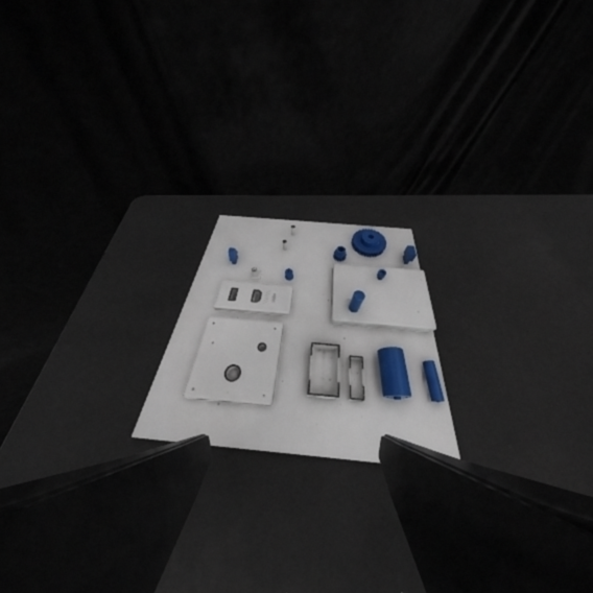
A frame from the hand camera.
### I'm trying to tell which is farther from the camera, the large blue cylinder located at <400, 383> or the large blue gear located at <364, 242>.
The large blue gear

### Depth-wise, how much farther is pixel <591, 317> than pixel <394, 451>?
Approx. 26.9 centimeters

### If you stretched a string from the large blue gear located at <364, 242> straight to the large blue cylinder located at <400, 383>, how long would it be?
Approx. 24.1 centimeters

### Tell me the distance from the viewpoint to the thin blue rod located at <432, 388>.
Approx. 27.7 centimeters

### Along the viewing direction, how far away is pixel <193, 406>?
Approx. 28.5 centimeters

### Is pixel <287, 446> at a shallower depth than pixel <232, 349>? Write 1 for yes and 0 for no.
1

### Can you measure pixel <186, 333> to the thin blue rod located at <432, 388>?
Approx. 34.3 centimeters

